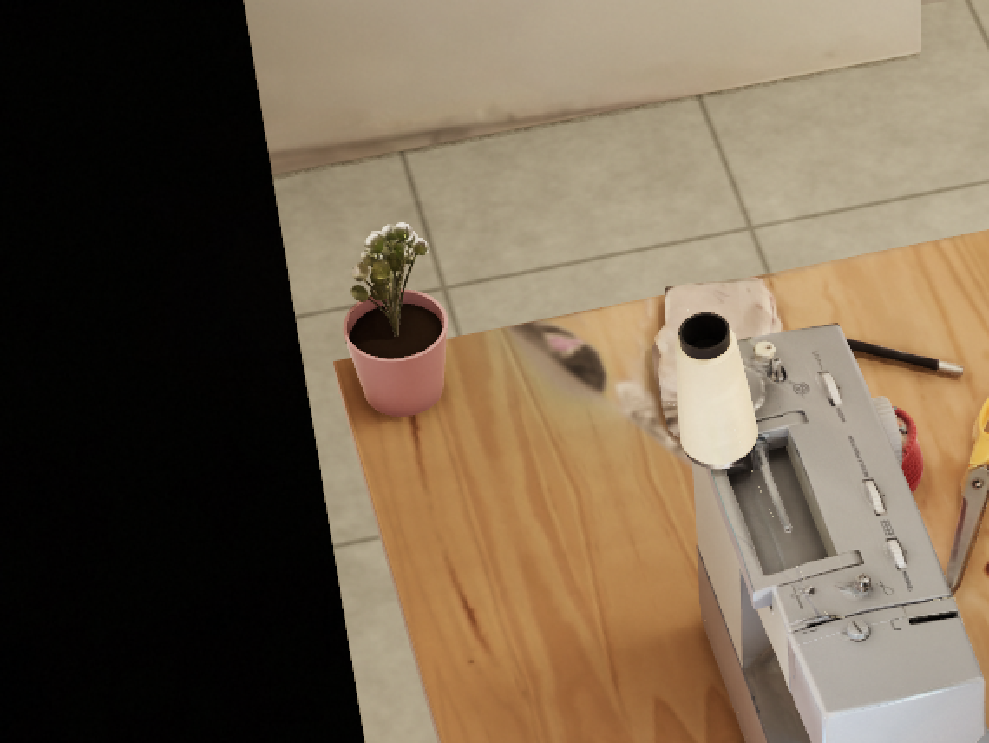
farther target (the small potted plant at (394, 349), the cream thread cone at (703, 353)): the small potted plant
